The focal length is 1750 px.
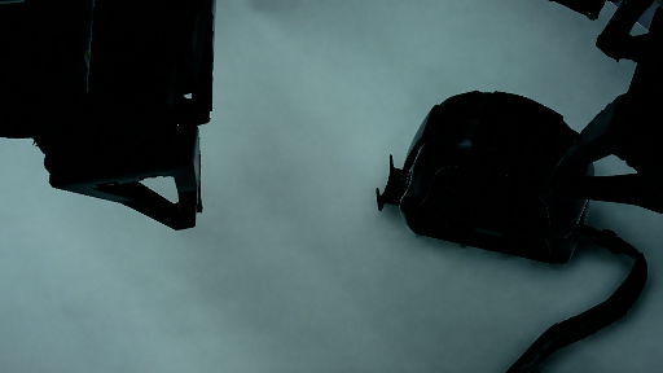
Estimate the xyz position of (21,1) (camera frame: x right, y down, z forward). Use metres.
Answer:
(-0.110, -0.066, 0.623)

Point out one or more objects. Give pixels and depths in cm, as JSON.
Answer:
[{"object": "black rounded gadget", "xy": [442, 194], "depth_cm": 85.6}]

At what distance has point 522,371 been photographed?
829 mm

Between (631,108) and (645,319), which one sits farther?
(645,319)

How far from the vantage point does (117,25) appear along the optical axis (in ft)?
2.420

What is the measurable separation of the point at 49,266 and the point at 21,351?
53 millimetres

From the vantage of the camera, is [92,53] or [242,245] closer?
[92,53]

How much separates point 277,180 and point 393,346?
0.414 feet

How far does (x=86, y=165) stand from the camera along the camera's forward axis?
0.763 meters

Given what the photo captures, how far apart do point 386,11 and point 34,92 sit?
0.378 m

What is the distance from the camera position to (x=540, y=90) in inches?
37.26

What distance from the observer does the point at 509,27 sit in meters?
0.978

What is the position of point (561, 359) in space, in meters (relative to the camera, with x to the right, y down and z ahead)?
(0.110, 0.083, 0.841)

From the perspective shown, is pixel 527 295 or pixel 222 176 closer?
pixel 527 295

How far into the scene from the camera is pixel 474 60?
96.7 centimetres

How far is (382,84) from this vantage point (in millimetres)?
967

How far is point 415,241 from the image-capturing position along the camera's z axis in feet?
2.945

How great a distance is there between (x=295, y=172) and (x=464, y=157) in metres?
0.139
